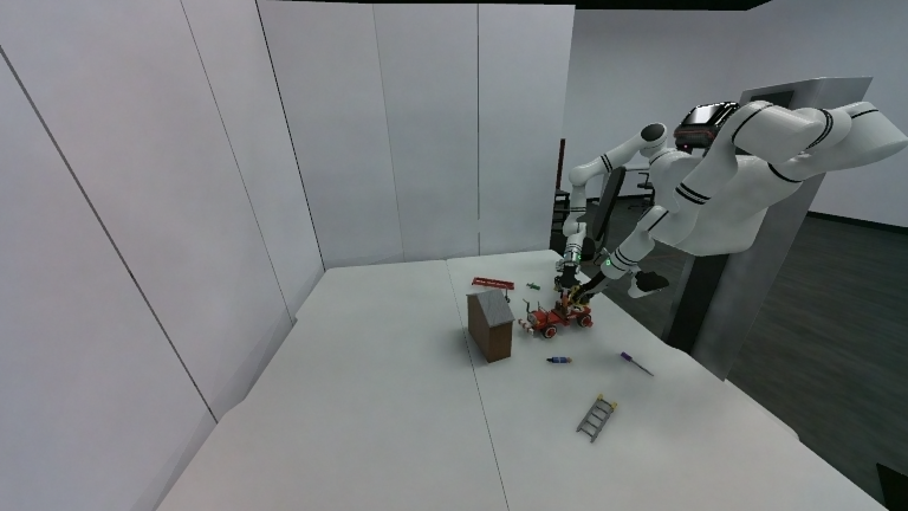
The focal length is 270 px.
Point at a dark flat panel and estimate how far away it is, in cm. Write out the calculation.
Position in the image: (620, 173)
Endpoints: (586, 261), (625, 168)
Apparent size = √((625 − 586)² + (261 − 168)²) = 101 px
Actual size ≈ 69.4 cm
Depth = focal length × actual size / apparent size = 270 × 69.4 / 101 = 185.5 cm
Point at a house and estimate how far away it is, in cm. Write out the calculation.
Position in the image: (495, 329)
Endpoints: (489, 289), (494, 361)
Apparent size = √((494 − 489)² + (361 − 289)²) = 72 px
Actual size ≈ 19.9 cm
Depth = focal length × actual size / apparent size = 270 × 19.9 / 72 = 74.6 cm
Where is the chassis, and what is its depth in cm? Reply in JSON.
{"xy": [546, 316], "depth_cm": 81.4}
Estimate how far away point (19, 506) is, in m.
0.315
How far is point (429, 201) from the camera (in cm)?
130.6
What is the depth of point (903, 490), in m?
1.017
